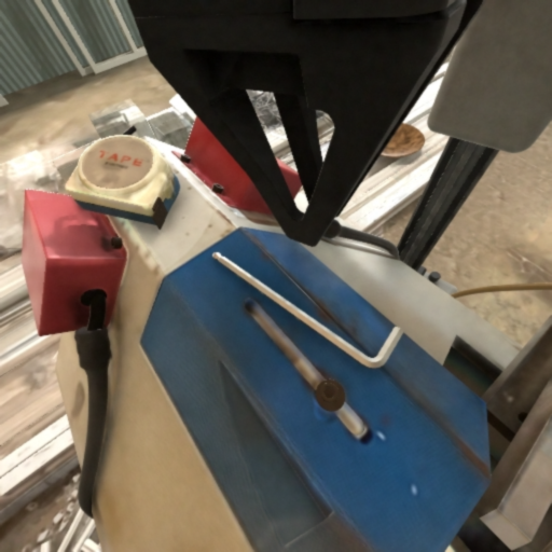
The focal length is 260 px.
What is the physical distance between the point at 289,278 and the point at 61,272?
160 millimetres

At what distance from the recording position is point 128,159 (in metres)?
0.184

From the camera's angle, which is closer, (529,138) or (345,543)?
(345,543)

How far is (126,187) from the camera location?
6.87 inches

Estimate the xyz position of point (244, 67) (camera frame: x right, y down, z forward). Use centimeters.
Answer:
(-0.8, -5.0, 6.2)

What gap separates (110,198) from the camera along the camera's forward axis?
0.574ft

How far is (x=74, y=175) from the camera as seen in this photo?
7.04 inches

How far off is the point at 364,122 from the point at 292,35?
0.019 metres

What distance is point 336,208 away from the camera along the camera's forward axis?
83 millimetres

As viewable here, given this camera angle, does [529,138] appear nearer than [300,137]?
No

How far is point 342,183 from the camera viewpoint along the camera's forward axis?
0.232 feet

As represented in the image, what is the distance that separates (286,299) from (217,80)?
10.9 cm

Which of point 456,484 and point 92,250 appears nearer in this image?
point 456,484

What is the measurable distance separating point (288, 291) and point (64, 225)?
184 mm

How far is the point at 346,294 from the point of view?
0.184 metres

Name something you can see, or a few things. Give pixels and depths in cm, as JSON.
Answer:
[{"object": "tape measure", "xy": [125, 161], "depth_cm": 18.3}, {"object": "hex key", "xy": [361, 359], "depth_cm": 12.7}]

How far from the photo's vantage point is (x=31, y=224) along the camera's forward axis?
19.8cm

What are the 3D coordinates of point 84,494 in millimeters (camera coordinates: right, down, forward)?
(-219, 250, 293)
